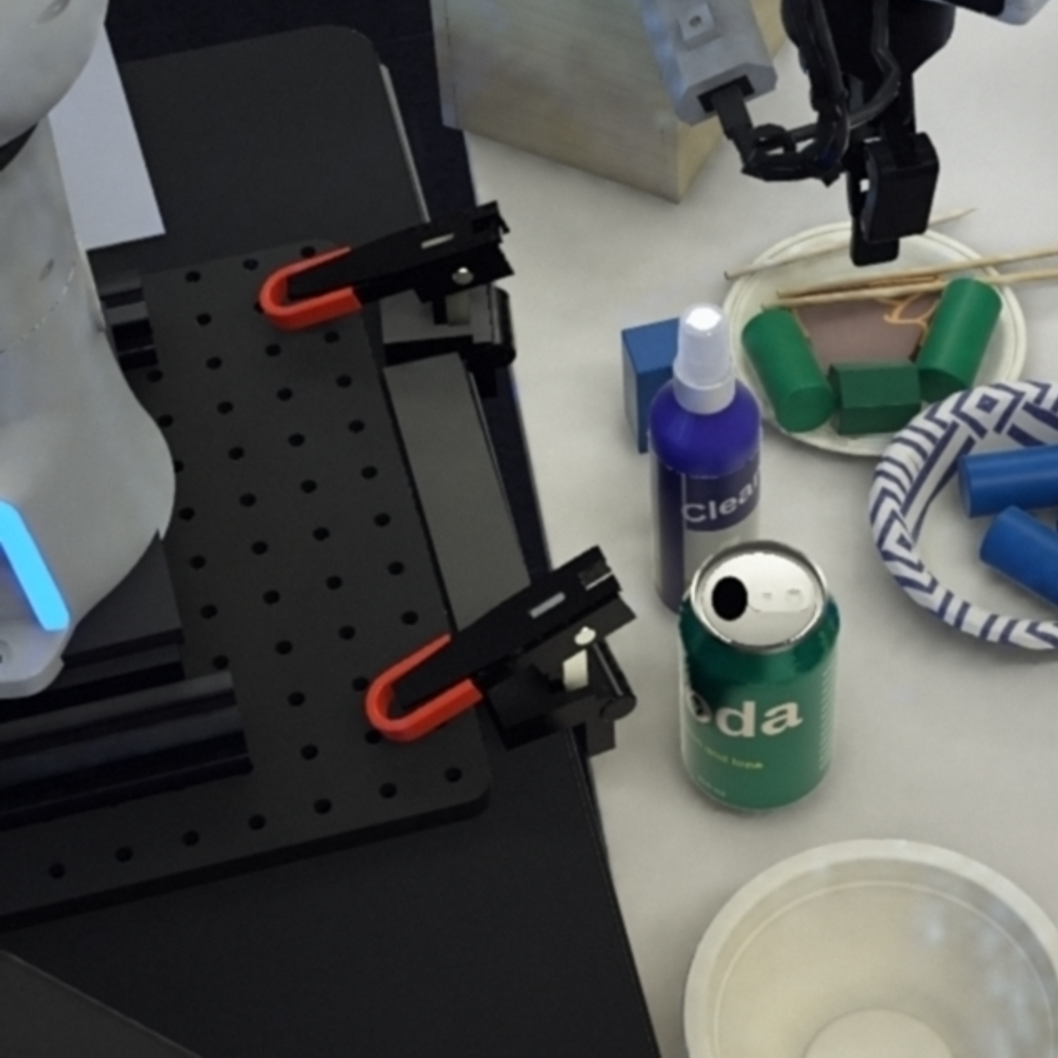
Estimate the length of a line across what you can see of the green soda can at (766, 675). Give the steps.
True size ≈ 6.5 cm
Edge pixels: (679, 675), (838, 675)
Apparent size = 838 − 679 = 159 px
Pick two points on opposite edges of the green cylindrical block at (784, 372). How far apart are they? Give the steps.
True size ≈ 2.9 cm
Edge pixels: (759, 384), (816, 358)
Apparent size = √((816 − 759)² + (384 − 358)²) = 63 px
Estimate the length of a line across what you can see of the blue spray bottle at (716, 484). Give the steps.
True size ≈ 4.8 cm
Edge pixels: (649, 484), (761, 484)
Apparent size = 761 − 649 = 112 px
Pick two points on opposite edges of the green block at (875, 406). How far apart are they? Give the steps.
True size ≈ 3.3 cm
Edge pixels: (872, 361), (877, 433)
Apparent size = √((877 − 872)² + (433 − 361)²) = 72 px
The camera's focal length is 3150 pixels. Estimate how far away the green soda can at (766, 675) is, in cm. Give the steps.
Depth = focal length × true size / apparent size = 3150 × 6.5 / 159 = 128.8 cm
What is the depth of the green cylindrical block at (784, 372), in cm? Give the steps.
Depth = focal length × true size / apparent size = 3150 × 2.9 / 63 = 145.0 cm
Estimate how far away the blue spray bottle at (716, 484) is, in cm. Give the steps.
Depth = focal length × true size / apparent size = 3150 × 4.8 / 112 = 135.0 cm
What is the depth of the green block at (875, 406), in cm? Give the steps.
Depth = focal length × true size / apparent size = 3150 × 3.3 / 72 = 144.4 cm
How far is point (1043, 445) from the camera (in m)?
1.44
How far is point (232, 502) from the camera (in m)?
1.29
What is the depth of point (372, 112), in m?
1.44
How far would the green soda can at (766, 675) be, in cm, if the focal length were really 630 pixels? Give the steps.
Depth = focal length × true size / apparent size = 630 × 6.5 / 159 = 25.8 cm
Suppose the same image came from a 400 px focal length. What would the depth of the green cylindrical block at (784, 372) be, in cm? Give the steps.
Depth = focal length × true size / apparent size = 400 × 2.9 / 63 = 18.4 cm
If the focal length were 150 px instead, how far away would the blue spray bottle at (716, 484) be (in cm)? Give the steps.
Depth = focal length × true size / apparent size = 150 × 4.8 / 112 = 6.4 cm
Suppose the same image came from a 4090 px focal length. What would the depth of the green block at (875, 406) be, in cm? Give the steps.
Depth = focal length × true size / apparent size = 4090 × 3.3 / 72 = 187.5 cm
